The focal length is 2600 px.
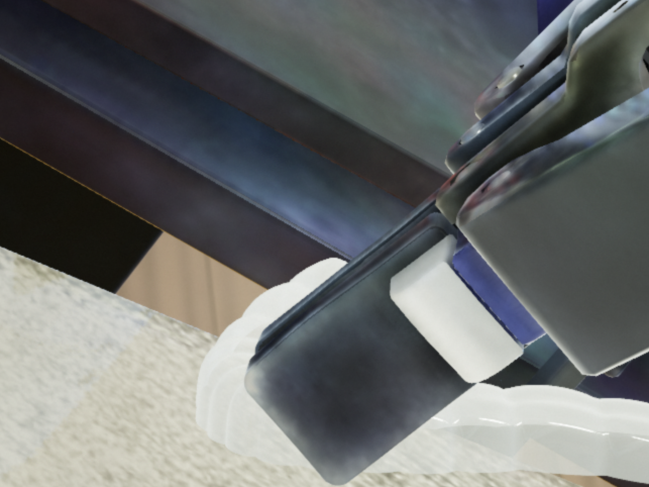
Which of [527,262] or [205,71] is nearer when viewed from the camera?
[527,262]

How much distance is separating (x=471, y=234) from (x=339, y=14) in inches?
15.52

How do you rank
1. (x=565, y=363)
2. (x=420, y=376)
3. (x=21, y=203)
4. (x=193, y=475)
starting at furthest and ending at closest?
(x=21, y=203) > (x=565, y=363) > (x=193, y=475) > (x=420, y=376)

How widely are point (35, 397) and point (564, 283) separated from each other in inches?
9.15

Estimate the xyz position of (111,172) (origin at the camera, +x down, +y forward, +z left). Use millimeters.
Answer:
(-18, 651, 53)

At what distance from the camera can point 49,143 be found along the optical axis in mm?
647

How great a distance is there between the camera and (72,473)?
0.528 meters

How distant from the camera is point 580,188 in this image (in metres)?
0.314

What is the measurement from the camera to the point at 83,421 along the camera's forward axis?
0.542 m

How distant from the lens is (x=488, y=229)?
32.8cm

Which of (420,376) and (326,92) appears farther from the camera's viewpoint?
(326,92)

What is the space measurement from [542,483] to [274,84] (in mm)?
128

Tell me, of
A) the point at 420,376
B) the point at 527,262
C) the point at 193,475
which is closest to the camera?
the point at 527,262

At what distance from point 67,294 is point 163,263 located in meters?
1.707

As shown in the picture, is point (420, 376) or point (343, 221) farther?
point (343, 221)

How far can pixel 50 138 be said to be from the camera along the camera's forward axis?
64.6 centimetres

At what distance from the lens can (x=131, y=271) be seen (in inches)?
33.51

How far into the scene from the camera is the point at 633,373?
0.703m

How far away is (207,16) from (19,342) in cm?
15.4

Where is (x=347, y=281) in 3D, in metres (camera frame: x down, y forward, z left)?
(0.005, 0.364, -0.003)

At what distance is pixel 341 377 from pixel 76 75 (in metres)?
0.296

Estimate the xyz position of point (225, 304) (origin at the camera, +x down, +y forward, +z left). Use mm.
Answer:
(54, 2285, 87)

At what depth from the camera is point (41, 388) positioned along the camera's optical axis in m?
0.542
